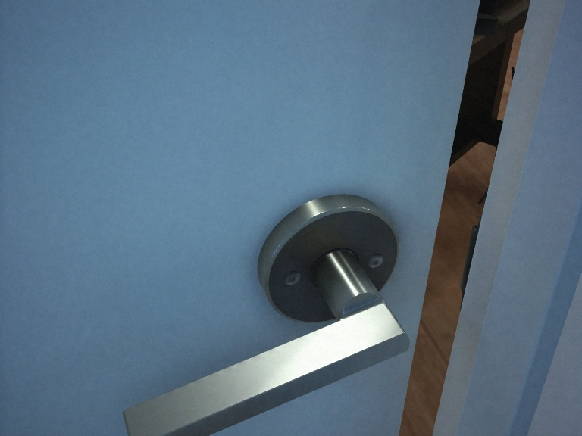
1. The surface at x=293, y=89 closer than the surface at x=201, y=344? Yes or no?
Yes
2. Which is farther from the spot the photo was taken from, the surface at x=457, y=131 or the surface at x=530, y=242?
surface at x=457, y=131
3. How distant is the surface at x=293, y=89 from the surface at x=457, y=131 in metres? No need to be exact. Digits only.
1.83
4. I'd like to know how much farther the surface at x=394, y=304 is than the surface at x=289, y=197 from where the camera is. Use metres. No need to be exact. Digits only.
0.06
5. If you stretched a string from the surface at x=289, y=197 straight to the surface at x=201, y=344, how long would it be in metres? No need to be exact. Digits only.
0.09
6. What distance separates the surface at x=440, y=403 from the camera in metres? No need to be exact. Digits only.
0.41
